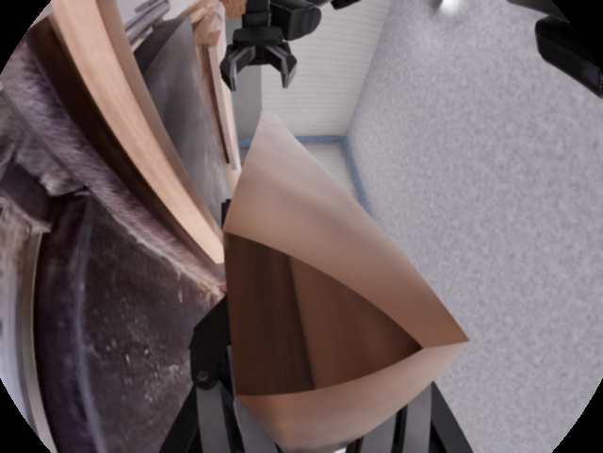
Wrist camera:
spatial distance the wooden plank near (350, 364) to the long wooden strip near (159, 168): 19.5 cm
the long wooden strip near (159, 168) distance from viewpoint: 16.7 cm
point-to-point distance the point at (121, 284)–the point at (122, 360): 6.7 cm
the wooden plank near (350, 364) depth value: 5.2 cm
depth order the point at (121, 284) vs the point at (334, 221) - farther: The point at (121, 284)
